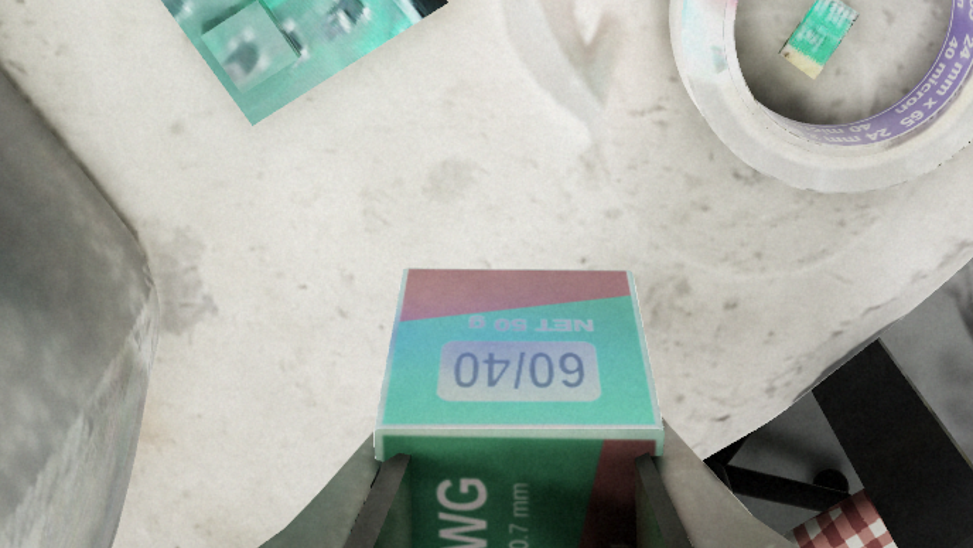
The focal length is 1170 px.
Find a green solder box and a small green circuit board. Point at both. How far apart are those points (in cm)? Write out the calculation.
Green solder box: at (497, 506), depth ≈ 12.7 cm
Small green circuit board: at (826, 33), depth ≈ 35.8 cm
Gap in the image plane ≈ 11.9 cm
Depth gap = 35.8 - 12.7 = 23.1 cm
Straight-line distance = √(gap in the image plane² + depth gap²) = √(11.9² + 23.1²) = 26.0 cm
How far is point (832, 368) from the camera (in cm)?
40.7
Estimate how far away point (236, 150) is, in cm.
36.1
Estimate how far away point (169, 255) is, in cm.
37.0
